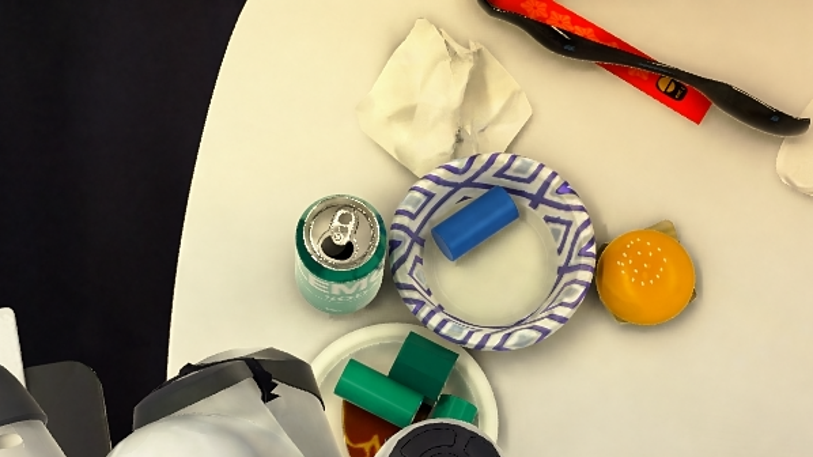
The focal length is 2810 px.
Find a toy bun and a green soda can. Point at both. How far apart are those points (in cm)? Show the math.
Toy bun: pixel (632, 287), depth: about 206.9 cm
Green soda can: pixel (322, 256), depth: about 198.5 cm
Gap in the image plane: about 23.0 cm
Depth gap = 206.9 - 198.5 = 8.4 cm
Total distance = sqrt(gap in the image plane^2 + depth gap^2) = sqrt(23.0^2 + 8.4^2) = 24.5 cm
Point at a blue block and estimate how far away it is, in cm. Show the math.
Pixel: (496, 200)
Edges: (438, 247), (512, 198)
Apparent size = sqrt((512 - 438)^2 + (247 - 198)^2) = 89 px
Actual size: about 6.5 cm
Distance = focal length * actual size / apparent size = 2810 * 6.5 / 89 = 205.2 cm
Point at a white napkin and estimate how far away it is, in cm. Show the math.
Pixel: (437, 93)
Edges: (403, 164), (486, 50)
Apparent size = sqrt((486 - 403)^2 + (164 - 50)^2) = 141 px
Actual size: about 11.0 cm
Distance = focal length * actual size / apparent size = 2810 * 11.0 / 141 = 219.2 cm
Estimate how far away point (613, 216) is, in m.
2.11
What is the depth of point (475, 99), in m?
2.13
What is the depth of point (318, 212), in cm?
199.3
